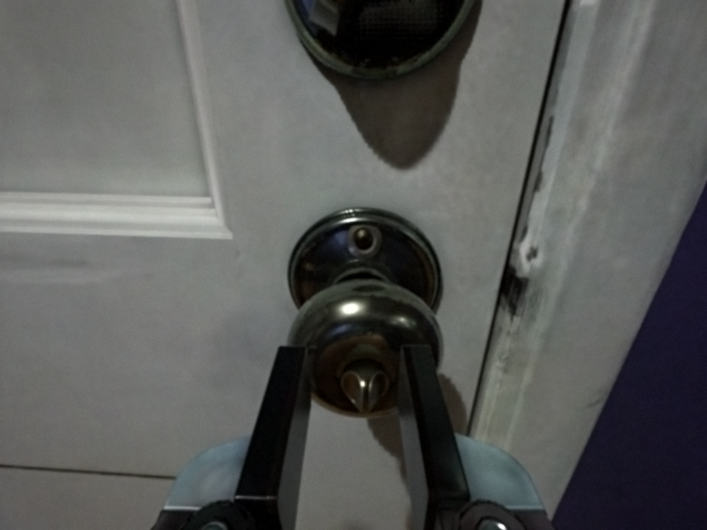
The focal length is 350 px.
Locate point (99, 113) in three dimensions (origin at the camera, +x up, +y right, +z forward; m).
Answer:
(0.065, -0.110, 0.150)

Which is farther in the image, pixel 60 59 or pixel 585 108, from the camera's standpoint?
pixel 60 59

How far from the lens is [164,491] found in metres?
0.273

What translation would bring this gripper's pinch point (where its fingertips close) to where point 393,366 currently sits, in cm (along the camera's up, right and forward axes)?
(-0.1, 1.2, 1.2)

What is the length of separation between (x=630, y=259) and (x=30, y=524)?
0.489 metres

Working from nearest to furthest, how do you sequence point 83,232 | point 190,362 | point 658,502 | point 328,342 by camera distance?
1. point 328,342
2. point 83,232
3. point 190,362
4. point 658,502

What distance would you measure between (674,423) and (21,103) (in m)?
0.353

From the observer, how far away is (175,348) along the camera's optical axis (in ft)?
0.605

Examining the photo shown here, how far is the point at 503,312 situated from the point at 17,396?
28.3 centimetres

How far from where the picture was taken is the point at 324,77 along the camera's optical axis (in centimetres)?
12.3

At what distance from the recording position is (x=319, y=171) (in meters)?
0.138

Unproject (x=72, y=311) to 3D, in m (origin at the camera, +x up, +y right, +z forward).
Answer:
(-0.024, -0.144, 0.177)

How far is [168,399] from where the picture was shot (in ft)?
0.662

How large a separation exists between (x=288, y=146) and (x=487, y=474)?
4.77 inches

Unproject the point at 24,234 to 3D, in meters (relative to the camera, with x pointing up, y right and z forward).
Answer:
(0.014, -0.151, 0.159)

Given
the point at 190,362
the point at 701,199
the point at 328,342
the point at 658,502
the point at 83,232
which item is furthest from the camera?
the point at 658,502

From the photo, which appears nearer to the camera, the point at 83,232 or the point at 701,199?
the point at 701,199

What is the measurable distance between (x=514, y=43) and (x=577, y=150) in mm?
42

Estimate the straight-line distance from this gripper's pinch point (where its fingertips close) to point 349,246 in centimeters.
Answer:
6.0

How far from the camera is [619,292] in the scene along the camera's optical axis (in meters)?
0.133

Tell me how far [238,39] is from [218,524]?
13.6 cm

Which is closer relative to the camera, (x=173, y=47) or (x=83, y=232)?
(x=173, y=47)

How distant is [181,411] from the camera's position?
20.6 cm

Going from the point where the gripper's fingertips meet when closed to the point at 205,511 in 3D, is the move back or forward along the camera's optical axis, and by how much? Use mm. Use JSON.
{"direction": "back", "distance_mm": 42}

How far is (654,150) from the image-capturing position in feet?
0.362

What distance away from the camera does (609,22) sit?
105 mm

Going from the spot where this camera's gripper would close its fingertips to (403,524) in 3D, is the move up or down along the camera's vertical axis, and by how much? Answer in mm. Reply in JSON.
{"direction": "down", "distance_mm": 153}
